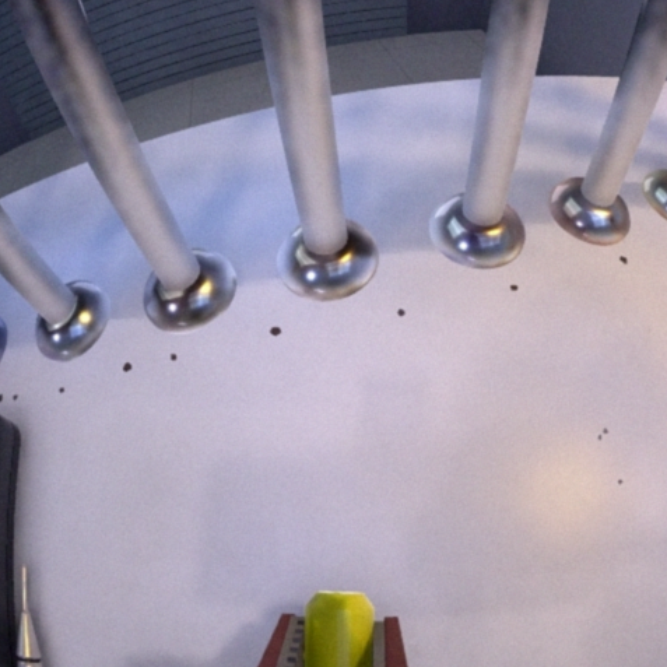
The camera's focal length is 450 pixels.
Between the metal bars at (51,28) and the silver precision screwdriver at (31,649), the one that comes first in depth is the metal bars.
The camera is separated from the spot at pixel (587,227) by 0.212 metres.
From the viewpoint of this photo, the spot at pixel (35,629) is 0.146 metres away.
Depth comparison of the spot at pixel (287,182) and the spot at pixel (571,182): the farther is the spot at pixel (287,182).
